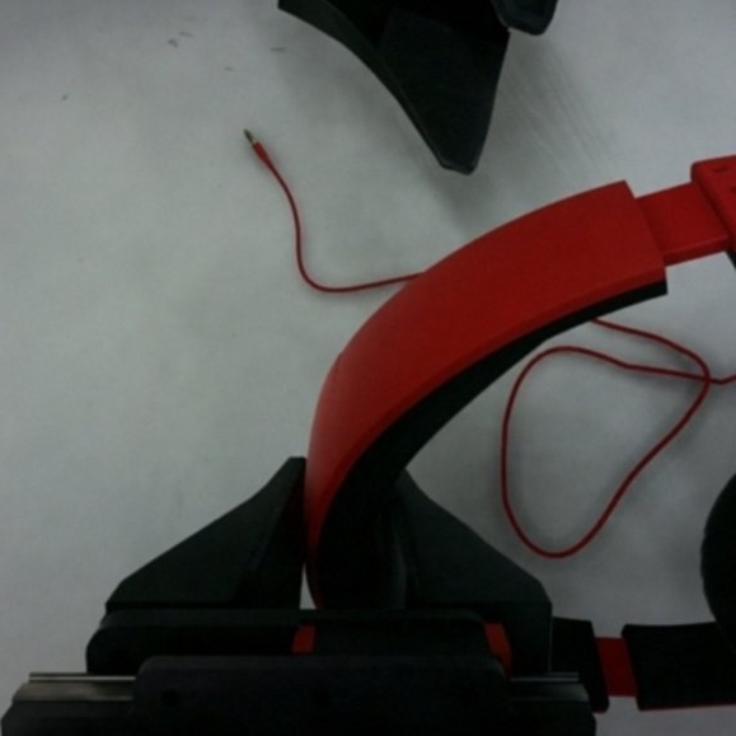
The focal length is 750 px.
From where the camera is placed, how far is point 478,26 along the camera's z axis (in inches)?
12.56

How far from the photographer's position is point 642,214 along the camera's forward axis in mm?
127

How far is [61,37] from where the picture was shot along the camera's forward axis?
59.2 centimetres

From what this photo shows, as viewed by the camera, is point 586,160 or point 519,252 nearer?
point 519,252

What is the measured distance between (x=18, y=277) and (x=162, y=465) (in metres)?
0.189

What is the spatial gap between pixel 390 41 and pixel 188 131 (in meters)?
0.250

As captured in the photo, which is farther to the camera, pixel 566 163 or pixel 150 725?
pixel 566 163

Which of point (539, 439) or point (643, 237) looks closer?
point (643, 237)

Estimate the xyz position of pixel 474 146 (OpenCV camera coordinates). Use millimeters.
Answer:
(42, -86, 294)

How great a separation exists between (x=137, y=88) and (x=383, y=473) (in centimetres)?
48.7

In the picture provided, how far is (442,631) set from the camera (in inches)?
4.43

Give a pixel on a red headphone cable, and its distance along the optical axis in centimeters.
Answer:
[690, 355], 35.6 centimeters

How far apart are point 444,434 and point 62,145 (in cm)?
36.4

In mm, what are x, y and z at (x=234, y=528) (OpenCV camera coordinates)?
(-26, 31, 146)

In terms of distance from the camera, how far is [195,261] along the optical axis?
1.559ft

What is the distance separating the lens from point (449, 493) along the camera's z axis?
0.376 meters

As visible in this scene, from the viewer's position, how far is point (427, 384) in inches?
5.24

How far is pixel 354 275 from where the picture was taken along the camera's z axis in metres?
0.437
